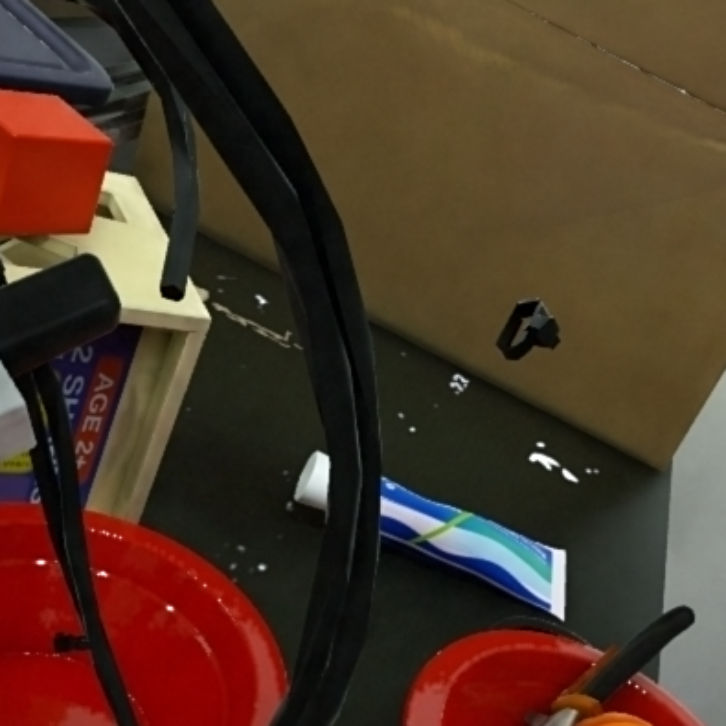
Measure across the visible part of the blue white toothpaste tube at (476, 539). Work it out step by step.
Physical size: about 3.4 cm
Endpoints: (462, 573), (485, 520)
Size in pixels = sqrt((485 - 462)^2 + (573 - 520)^2) = 58 px
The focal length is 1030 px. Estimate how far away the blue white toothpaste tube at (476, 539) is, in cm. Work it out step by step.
Distance = focal length * physical size / size in pixels = 1030 * 3.4 / 58 = 60.4 cm
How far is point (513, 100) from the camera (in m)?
0.76
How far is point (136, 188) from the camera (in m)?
0.53
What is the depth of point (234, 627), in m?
0.43
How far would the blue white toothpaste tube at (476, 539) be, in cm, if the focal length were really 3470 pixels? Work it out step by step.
Distance = focal length * physical size / size in pixels = 3470 * 3.4 / 58 = 203.4 cm
